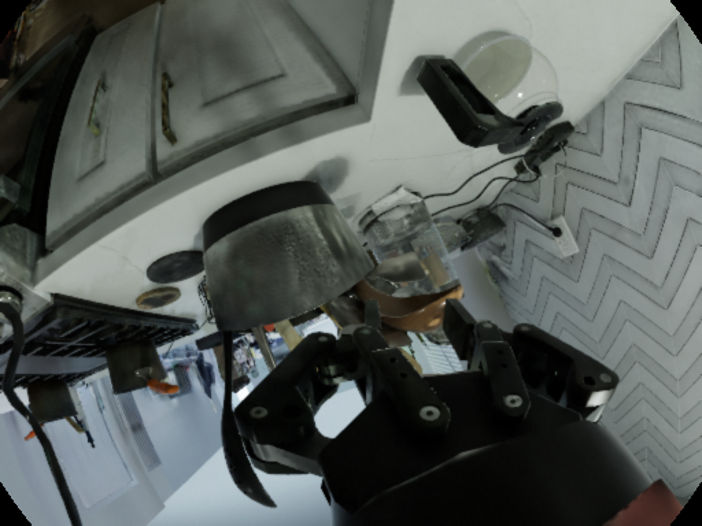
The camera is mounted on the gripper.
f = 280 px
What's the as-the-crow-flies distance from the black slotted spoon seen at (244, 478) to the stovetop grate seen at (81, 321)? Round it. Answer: 38 cm.
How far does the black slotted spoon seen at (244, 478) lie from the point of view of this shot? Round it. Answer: 21 cm.
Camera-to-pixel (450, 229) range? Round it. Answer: 83 cm.
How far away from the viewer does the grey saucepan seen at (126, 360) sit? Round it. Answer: 50 cm.
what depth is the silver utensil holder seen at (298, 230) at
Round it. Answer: 31 cm.
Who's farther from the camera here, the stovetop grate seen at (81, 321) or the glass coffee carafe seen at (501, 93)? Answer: The stovetop grate.
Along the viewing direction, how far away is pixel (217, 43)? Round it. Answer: 35 cm.
